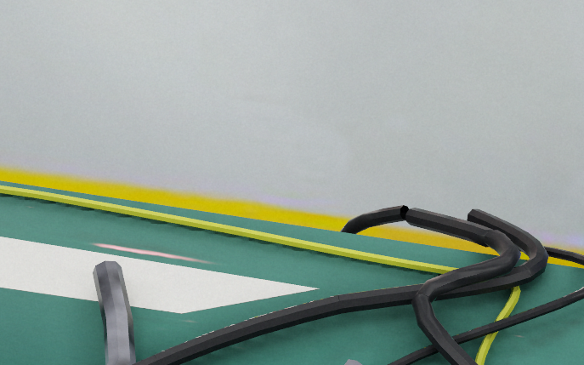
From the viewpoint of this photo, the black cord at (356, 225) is 0.61 m away.
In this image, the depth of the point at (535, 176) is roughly 1.56 m.
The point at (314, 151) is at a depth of 1.60 m.
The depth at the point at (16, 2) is 1.75 m.
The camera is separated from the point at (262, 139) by 1.61 m.
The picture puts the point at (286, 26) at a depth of 1.70 m.
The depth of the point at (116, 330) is 0.54 m.
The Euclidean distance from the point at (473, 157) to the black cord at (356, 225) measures 0.97 m.
